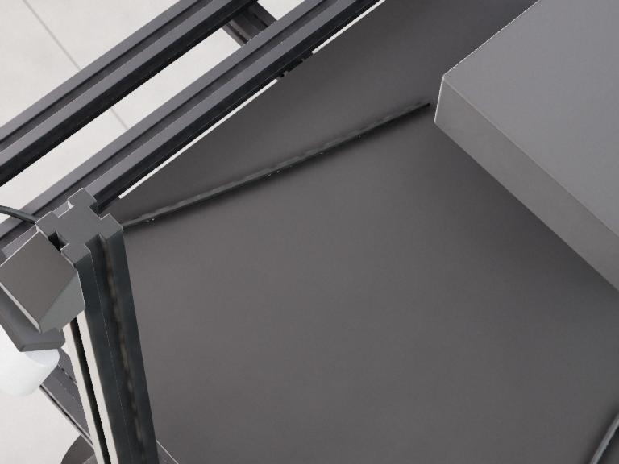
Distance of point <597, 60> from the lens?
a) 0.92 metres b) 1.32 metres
b)
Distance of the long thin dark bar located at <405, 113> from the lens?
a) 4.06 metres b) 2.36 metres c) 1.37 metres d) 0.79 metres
c)
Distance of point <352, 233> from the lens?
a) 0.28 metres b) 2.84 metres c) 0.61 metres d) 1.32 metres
d)
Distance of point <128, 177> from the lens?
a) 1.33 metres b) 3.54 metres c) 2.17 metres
a)
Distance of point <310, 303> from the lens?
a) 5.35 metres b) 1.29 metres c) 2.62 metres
b)
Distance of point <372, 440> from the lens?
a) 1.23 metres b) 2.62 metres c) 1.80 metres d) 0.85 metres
a)
